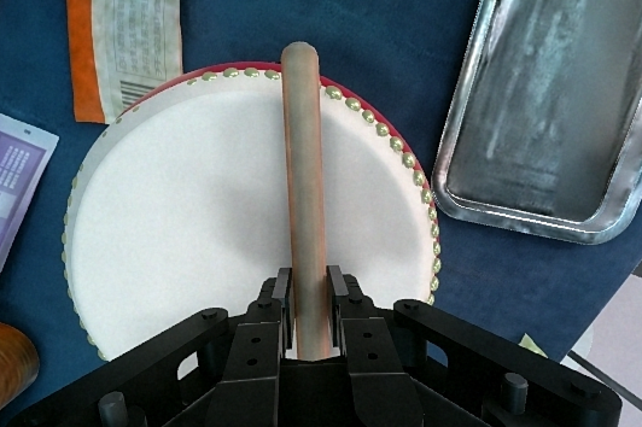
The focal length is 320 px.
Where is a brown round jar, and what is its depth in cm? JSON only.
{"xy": [4, 346], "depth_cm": 28.6}
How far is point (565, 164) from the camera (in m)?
0.281
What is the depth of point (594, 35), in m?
0.259
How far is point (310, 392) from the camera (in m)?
0.073
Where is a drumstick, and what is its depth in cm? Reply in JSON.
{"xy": [304, 243], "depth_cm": 13.9}
